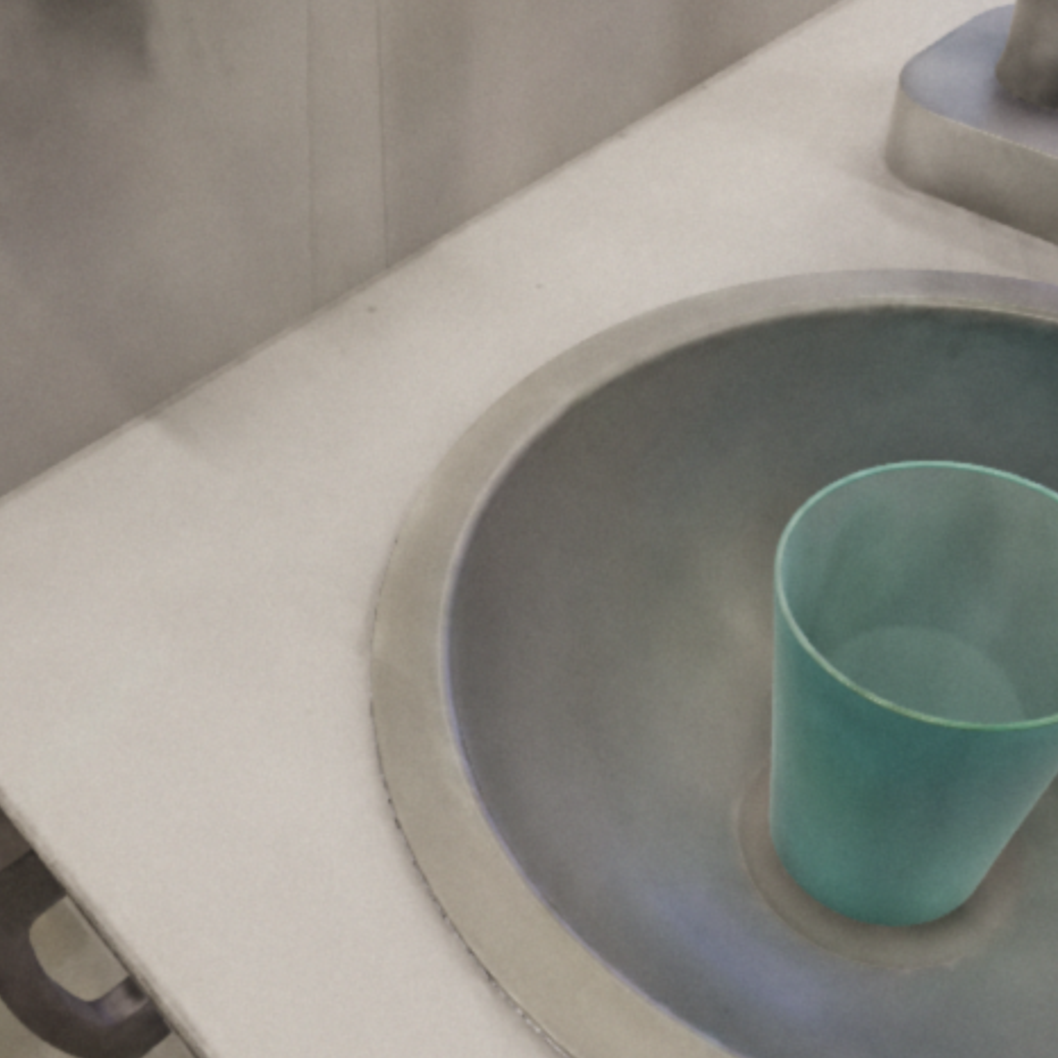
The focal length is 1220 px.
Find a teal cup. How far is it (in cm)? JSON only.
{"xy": [954, 727], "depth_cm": 15.2}
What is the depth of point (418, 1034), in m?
0.140
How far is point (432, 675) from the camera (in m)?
0.169
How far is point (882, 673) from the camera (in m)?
0.215
